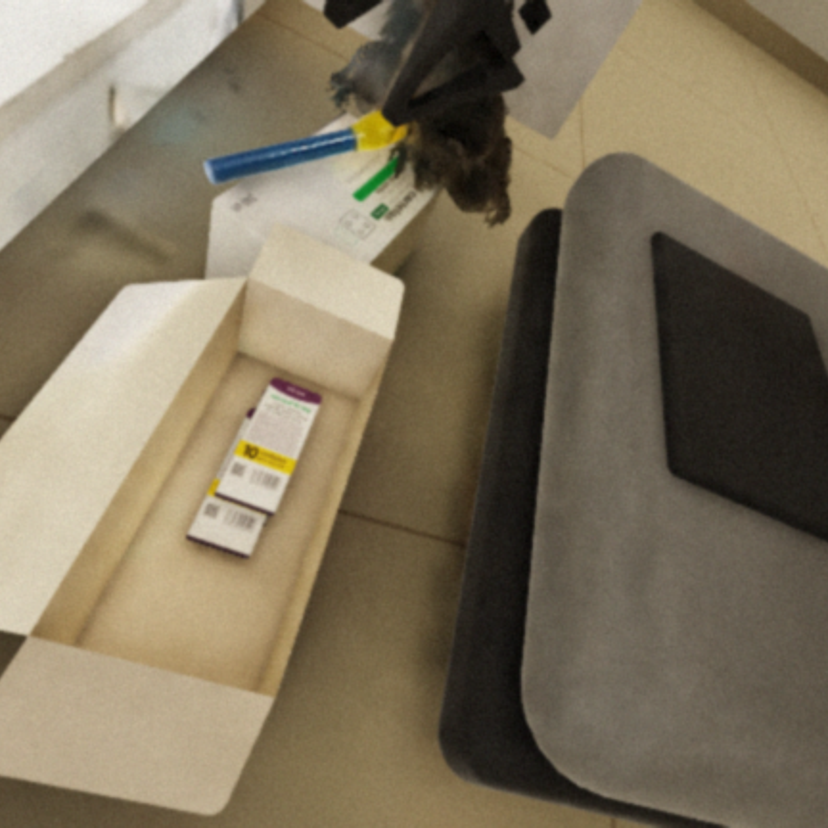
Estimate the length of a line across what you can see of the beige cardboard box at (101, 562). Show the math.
Actual size ≈ 27.2 cm
Opposite edges: (29, 779), (196, 280)
Apparent size = √((196 − 29)² + (779 − 280)²) = 526 px
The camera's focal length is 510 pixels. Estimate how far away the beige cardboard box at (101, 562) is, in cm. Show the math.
Distance from the camera = focal length × actual size ÷ apparent size = 510 × 27.2 ÷ 526 = 26.4 cm
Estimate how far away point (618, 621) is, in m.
0.218
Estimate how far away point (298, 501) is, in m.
0.371
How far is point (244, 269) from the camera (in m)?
0.387
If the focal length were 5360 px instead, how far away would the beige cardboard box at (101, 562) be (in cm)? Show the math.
Distance from the camera = focal length × actual size ÷ apparent size = 5360 × 27.2 ÷ 526 = 277.2 cm
